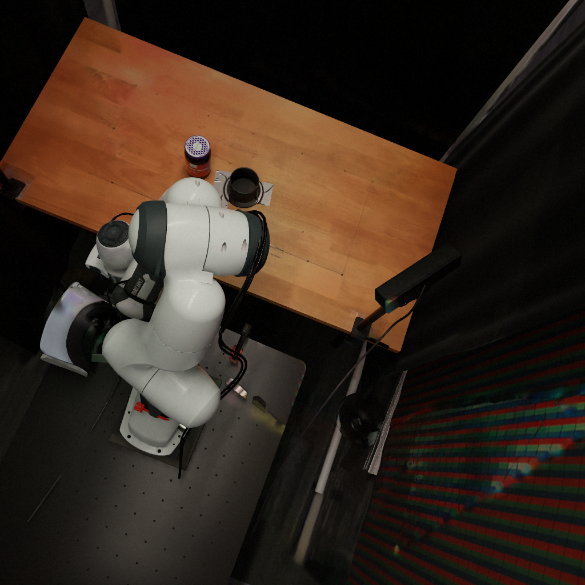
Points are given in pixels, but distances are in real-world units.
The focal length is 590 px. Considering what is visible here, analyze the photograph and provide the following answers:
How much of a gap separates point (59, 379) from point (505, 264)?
109.7cm

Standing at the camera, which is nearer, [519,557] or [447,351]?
[519,557]

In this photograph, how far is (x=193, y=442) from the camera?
1.439m

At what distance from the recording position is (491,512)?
1248 millimetres

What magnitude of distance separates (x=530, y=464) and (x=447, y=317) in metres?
0.384

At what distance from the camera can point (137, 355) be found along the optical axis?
3.376 ft

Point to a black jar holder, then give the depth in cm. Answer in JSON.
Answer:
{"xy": [232, 188], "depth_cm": 158.4}

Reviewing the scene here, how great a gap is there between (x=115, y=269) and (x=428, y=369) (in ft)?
3.898

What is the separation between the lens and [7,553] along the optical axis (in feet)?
4.478

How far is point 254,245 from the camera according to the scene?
2.985ft

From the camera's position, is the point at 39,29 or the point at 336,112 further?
the point at 336,112

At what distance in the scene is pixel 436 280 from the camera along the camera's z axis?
1138 mm

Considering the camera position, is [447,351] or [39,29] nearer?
[447,351]

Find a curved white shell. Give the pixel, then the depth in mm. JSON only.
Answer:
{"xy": [72, 332], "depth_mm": 1341}

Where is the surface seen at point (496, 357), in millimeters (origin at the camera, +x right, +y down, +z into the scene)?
(531, 169, 1525)

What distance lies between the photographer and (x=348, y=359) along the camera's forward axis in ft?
8.057

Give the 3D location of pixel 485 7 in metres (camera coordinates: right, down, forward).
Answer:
(0.503, -0.742, 1.526)

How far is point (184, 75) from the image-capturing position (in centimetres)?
172.4

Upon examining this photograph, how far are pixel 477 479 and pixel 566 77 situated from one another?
914 mm
